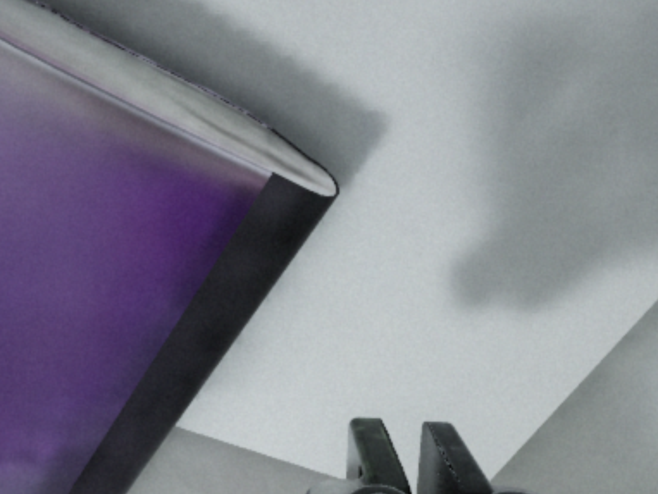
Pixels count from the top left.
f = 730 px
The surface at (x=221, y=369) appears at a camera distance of 21.6 centimetres.
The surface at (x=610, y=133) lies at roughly 18.5 centimetres from the camera.
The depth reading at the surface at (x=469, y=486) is 13.6 centimetres.
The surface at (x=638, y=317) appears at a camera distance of 21.5 centimetres.
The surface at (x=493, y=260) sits 20.2 centimetres from the camera.
